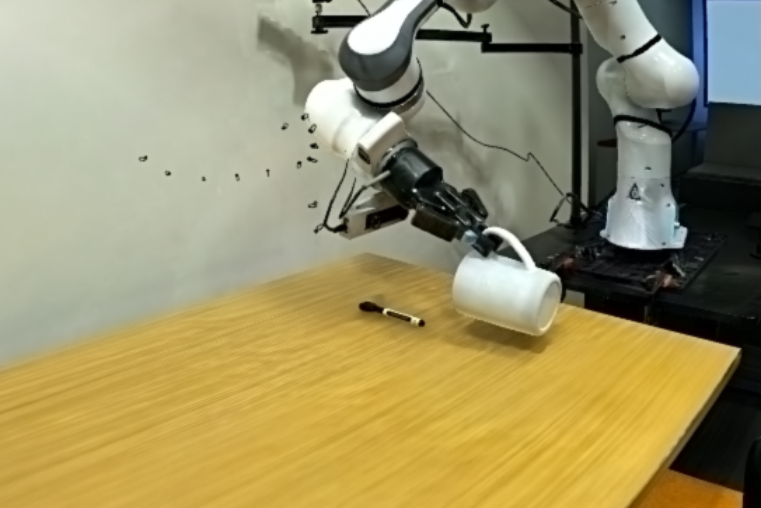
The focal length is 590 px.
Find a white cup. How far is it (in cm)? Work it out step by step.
Pixel: (520, 308)
Edge pixels: (459, 263), (560, 297)
Apparent span = sqrt((560 - 459)^2 + (297 - 263)^2) = 107 px
Actual span ≈ 13.8 cm
Depth = focal length * actual span / apparent span = 590 * 13.8 / 107 = 76.1 cm
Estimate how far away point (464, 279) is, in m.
0.74
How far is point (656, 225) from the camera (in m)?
1.11
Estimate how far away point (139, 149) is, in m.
0.95
